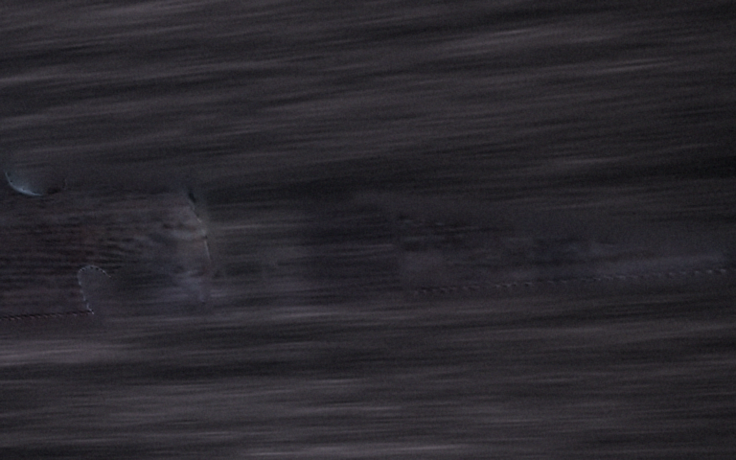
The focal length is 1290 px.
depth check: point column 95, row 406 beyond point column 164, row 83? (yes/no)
Yes.
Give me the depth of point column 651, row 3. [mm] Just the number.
575
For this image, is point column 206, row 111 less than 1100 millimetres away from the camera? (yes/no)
Yes.
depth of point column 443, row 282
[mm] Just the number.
660
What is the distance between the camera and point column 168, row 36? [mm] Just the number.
629
